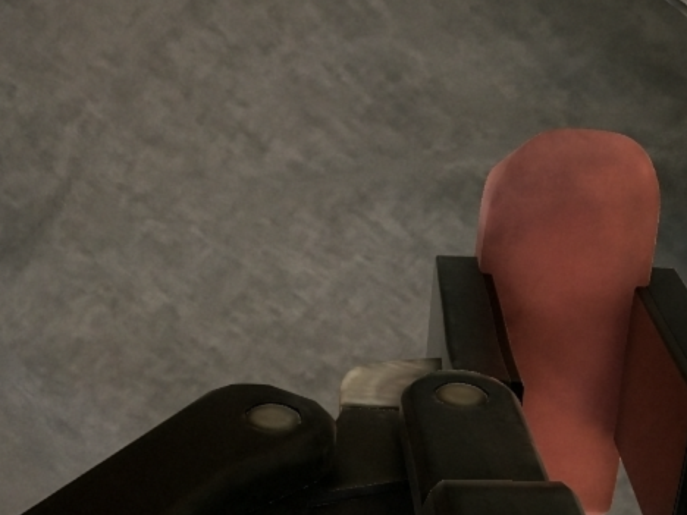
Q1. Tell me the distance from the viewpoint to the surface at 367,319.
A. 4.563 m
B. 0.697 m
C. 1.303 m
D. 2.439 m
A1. B

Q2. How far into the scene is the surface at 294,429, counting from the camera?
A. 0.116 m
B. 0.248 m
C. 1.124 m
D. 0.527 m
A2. A

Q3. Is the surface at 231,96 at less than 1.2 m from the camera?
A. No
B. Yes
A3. B

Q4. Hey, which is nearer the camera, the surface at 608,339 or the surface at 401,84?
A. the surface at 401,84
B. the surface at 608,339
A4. B

